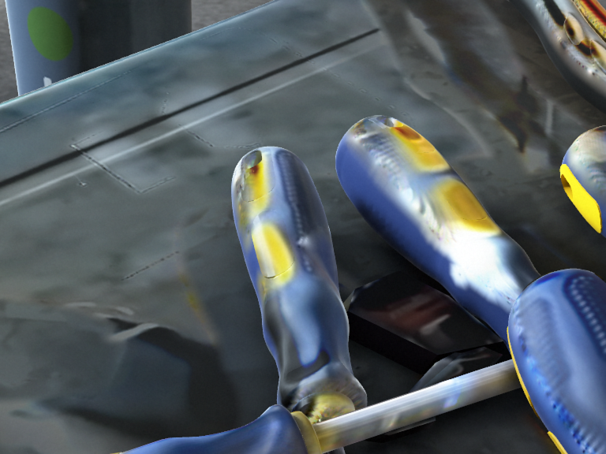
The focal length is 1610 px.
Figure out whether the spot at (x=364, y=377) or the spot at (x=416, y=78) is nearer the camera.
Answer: spot at (x=364, y=377)
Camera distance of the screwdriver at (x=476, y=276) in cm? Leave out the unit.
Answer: 39.4
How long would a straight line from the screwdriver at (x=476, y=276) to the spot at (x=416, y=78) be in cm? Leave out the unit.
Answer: 12.4
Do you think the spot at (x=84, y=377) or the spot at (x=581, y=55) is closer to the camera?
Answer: spot at (x=84, y=377)
